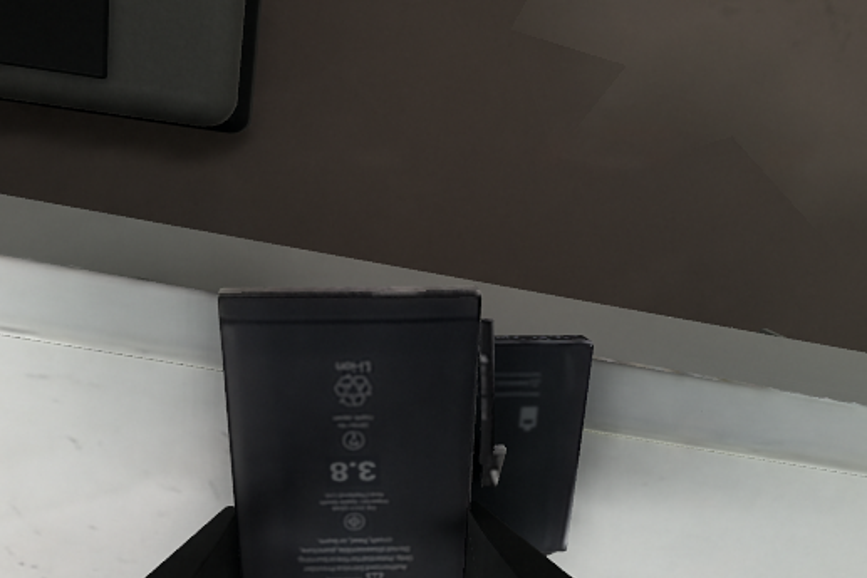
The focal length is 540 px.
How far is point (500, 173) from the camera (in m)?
0.854
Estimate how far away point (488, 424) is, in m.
0.094
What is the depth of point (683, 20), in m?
0.804
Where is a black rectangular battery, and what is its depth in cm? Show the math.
Pixel: (324, 441)
Endpoints: (233, 493), (501, 471)
Size in pixels = √((501 - 233)² + (493 - 471)²) = 269 px
Physical size ≈ 4.8 cm
Depth = focal length · physical size / size in pixels = 540 · 4.8 / 269 = 9.6 cm
